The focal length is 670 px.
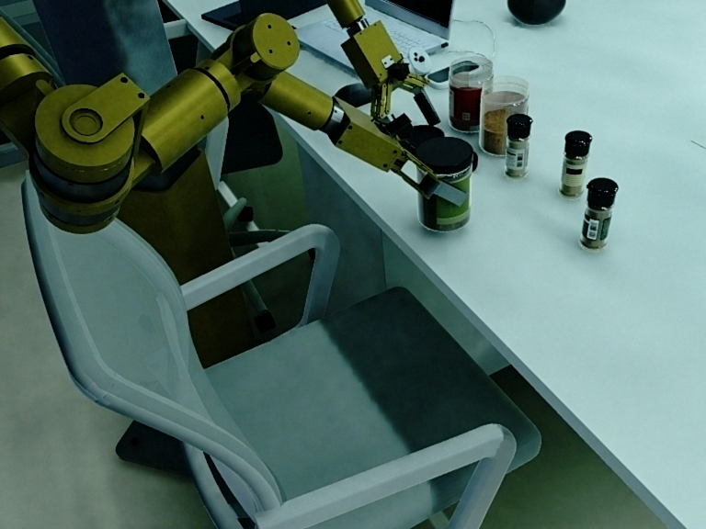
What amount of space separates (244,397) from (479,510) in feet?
1.453

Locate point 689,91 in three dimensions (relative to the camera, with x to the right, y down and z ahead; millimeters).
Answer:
(668, -343, 1329)

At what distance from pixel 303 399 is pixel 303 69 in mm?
810

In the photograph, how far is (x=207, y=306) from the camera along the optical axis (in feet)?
4.613

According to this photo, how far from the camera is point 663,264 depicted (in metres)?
0.955

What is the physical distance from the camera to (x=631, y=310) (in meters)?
0.893

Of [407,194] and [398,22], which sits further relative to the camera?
[398,22]

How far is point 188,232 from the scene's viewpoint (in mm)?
1296

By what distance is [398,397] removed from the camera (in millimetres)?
1142

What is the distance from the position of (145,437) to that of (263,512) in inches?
38.63

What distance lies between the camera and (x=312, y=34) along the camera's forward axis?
5.547ft

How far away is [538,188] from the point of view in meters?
1.125

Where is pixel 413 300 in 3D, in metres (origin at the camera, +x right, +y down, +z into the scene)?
(0.119, 0.072, 1.321)

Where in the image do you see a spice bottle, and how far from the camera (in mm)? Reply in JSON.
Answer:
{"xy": [588, 241], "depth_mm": 980}

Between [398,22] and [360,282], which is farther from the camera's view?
[398,22]

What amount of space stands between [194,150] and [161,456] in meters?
0.792

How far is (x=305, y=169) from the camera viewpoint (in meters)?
1.585
